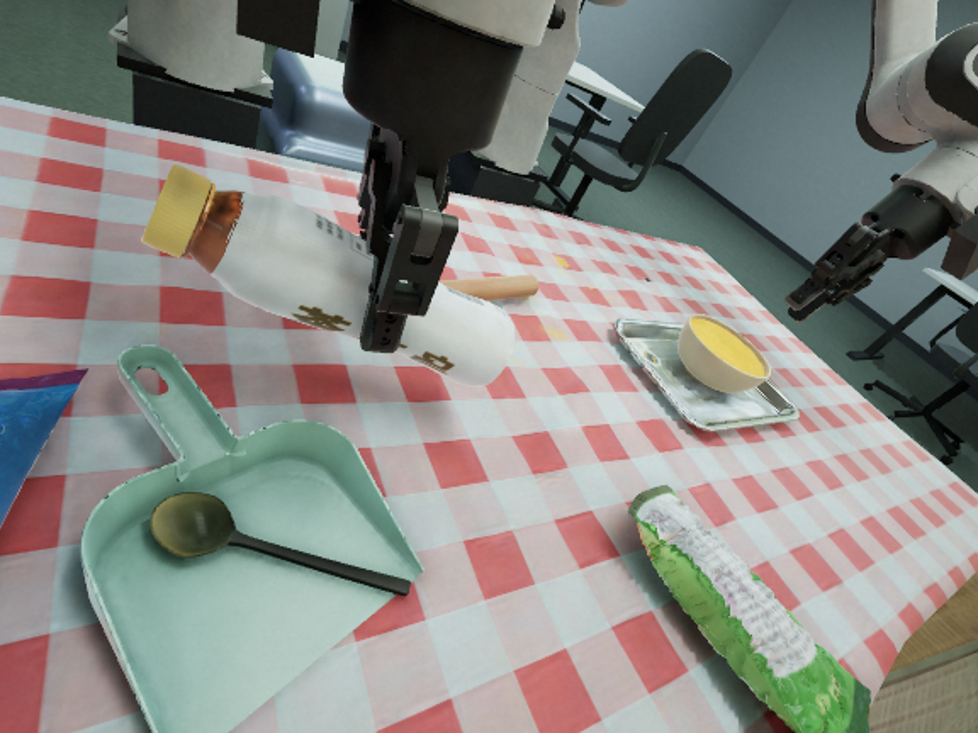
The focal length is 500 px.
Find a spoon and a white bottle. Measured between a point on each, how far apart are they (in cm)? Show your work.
Spoon: pixel (185, 525), depth: about 25.3 cm
White bottle: pixel (323, 282), depth: about 26.4 cm
Gap across the image: about 14.1 cm
Depth gap = 26.4 - 25.3 = 1.1 cm
Straight-line distance = sqrt(gap across the image^2 + depth gap^2) = sqrt(14.1^2 + 1.1^2) = 14.1 cm
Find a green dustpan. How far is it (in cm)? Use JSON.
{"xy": [287, 486], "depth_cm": 29.5}
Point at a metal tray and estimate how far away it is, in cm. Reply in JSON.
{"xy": [756, 408], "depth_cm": 64.2}
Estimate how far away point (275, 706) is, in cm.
22.1
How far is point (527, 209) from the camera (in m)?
0.810
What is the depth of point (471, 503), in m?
0.345
